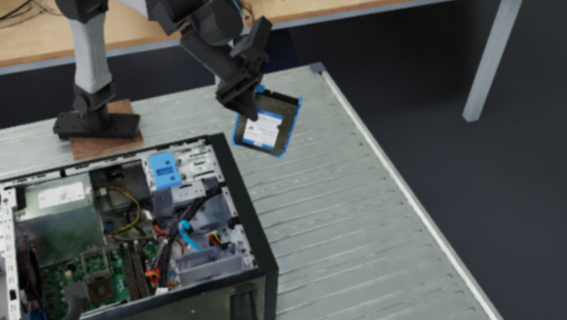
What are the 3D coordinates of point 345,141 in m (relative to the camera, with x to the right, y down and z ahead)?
(0.155, -0.045, 1.452)

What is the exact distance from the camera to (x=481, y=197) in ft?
7.68

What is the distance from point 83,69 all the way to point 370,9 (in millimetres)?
1111

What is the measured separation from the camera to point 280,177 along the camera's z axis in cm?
136.1

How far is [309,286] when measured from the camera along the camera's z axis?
3.813 feet

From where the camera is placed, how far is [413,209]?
131.1 cm

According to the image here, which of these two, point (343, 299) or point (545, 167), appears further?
point (545, 167)

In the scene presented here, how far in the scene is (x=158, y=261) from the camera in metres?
1.14

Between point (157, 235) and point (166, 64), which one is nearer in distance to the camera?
point (157, 235)

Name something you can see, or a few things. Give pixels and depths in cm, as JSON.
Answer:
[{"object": "hard disk", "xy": [255, 137], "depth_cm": 114.0}]

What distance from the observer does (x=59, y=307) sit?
43.01 inches

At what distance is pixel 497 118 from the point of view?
2679mm

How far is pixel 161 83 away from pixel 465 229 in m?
1.52

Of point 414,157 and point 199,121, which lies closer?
point 199,121

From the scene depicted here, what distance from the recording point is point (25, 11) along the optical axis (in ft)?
6.00

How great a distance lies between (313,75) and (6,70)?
906 millimetres

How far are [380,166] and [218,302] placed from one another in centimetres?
58.4

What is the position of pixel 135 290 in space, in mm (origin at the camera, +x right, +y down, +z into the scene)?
(-284, 249, 1121)
